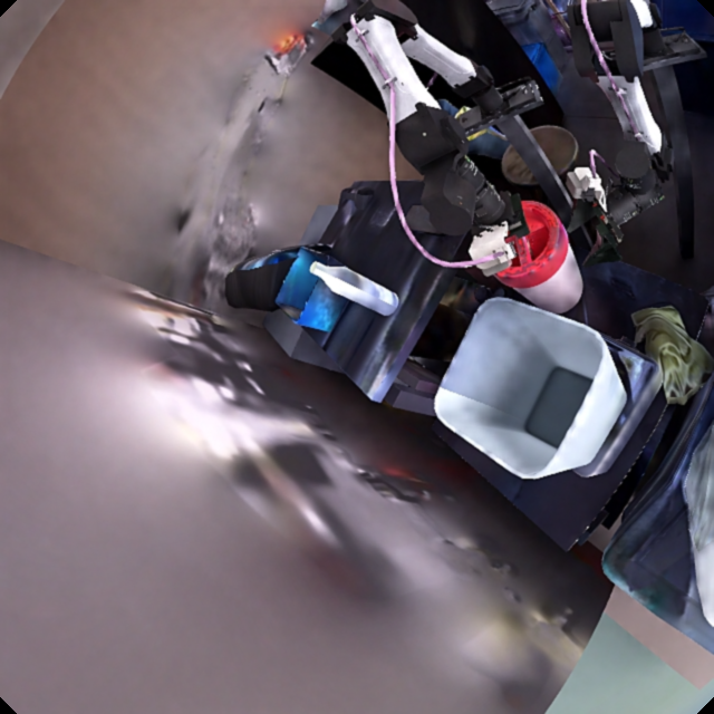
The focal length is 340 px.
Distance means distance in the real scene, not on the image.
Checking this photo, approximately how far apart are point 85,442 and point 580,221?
95.2cm

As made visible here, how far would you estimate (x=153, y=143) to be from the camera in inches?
42.33

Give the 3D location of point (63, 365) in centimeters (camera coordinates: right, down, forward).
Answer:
(-61.0, 1.7, 52.0)

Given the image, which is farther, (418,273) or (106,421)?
(418,273)

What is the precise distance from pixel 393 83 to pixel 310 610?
0.694m

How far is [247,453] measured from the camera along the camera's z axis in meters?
0.631

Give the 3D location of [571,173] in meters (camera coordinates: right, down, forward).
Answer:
(0.341, -0.292, 0.410)

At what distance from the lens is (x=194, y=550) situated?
35.3 centimetres

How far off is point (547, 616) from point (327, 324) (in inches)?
34.88

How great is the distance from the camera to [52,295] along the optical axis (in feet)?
2.451

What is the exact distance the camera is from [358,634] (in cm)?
33.5

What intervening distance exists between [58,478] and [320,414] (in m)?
0.759

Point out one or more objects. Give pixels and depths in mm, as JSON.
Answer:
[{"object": "yellow cloth", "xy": [667, 347], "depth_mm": 440}, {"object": "tall tapered container", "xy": [531, 384], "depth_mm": 449}, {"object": "red lidded white container", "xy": [560, 291], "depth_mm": 578}, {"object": "white bottle", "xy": [366, 293], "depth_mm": 696}]

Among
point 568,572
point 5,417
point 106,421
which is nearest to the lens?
point 5,417

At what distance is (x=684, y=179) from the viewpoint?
529mm

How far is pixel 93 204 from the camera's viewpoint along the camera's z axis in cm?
104.6

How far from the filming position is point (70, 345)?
23.55 inches

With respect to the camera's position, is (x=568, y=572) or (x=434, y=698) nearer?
(x=434, y=698)
